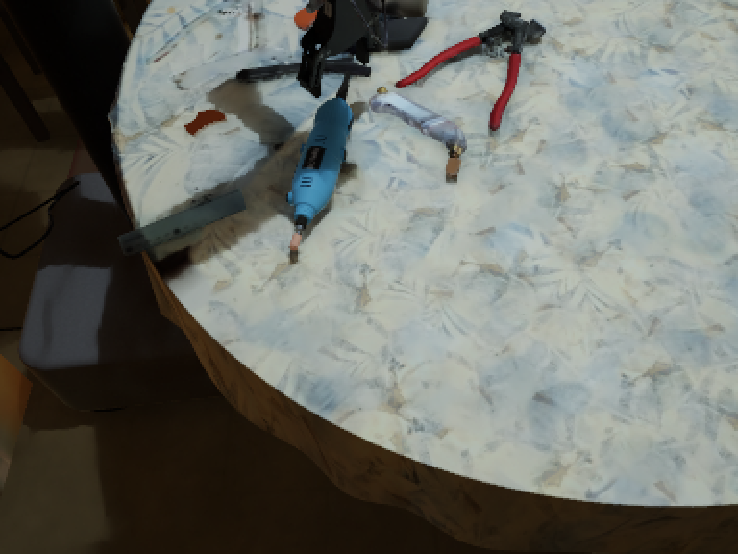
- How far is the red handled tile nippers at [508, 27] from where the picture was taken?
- 890 mm
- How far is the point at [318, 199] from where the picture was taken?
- 738 mm
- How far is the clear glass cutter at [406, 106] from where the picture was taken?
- 826 mm
